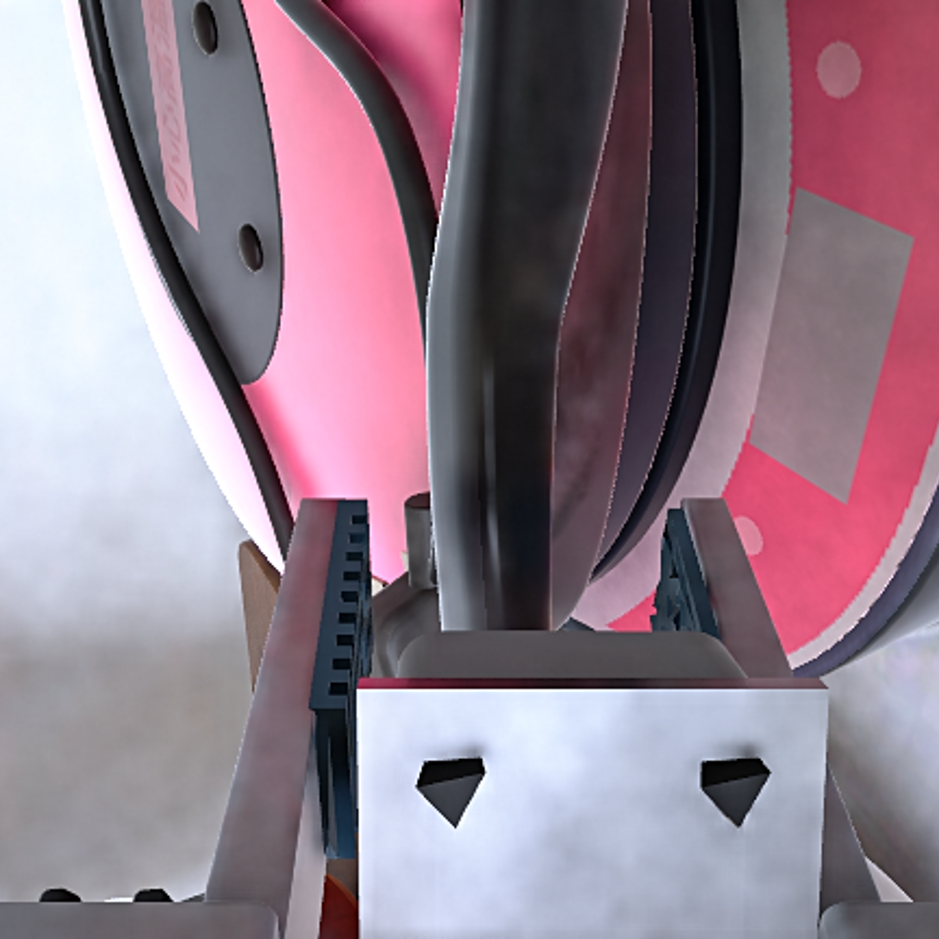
> How far must the fingertips go to be at pixel [605, 279] in cm? Leave out the unit.
6.6
> How big is the sideways gap from the hand to pixel [894, 435], and which way in cm? Leave out the unit. Use signs: + is left.
-7.2
> Ignoring left-right and up-down, how far ahead of the fingers along the approach axis is pixel [659, 248] in cm? Leave out the unit.
7.7
> lateral delta fingertips to pixel [659, 248]
(in cm) Leave out the unit. Use signs: + is left.
-3.0
> In the approach direction, what's the distance between the fingertips and pixel [894, 435] in cm? Leave out the unit.
5.3
